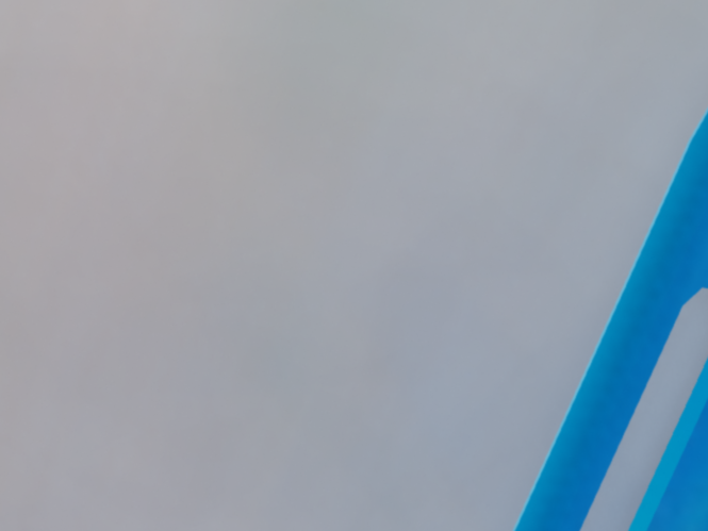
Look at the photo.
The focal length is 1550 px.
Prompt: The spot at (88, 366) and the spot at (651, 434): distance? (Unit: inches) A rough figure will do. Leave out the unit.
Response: 3

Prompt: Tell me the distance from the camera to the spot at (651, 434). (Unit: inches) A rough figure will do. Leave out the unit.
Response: 7

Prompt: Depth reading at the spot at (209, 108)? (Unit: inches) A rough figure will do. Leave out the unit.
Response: 8

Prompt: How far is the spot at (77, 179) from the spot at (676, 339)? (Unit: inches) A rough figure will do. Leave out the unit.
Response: 3

